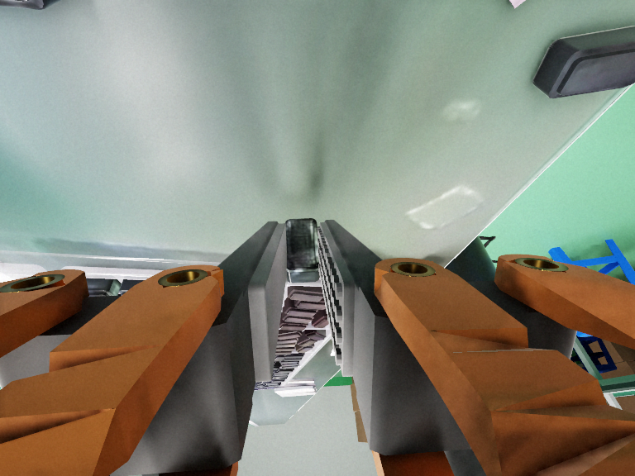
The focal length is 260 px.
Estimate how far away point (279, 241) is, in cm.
7.6
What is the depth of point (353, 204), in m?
0.143
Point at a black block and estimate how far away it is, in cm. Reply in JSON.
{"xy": [571, 77], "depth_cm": 8.2}
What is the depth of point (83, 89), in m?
0.089
